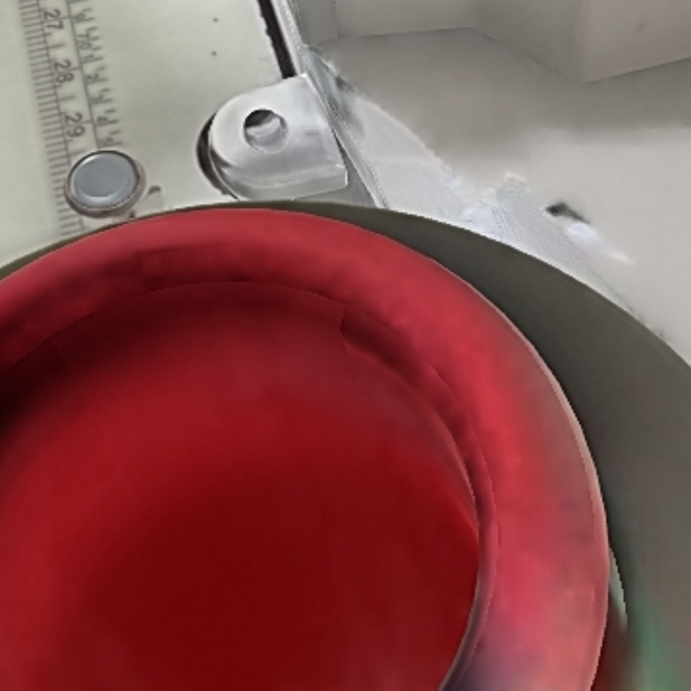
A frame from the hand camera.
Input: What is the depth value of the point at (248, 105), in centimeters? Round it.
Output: 41
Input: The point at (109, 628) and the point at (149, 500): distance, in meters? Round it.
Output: 0.01
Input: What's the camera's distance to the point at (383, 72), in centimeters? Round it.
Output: 41
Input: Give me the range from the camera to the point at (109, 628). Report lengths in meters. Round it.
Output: 0.08
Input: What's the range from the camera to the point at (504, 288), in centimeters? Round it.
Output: 6
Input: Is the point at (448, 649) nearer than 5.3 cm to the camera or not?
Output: no
